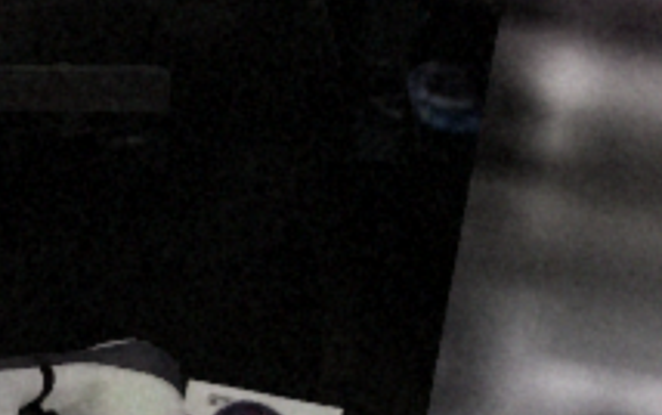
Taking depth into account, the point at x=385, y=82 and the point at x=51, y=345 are 2 feet apart.
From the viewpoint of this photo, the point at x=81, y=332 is 15 feet away.
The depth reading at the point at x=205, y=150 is 15 feet.
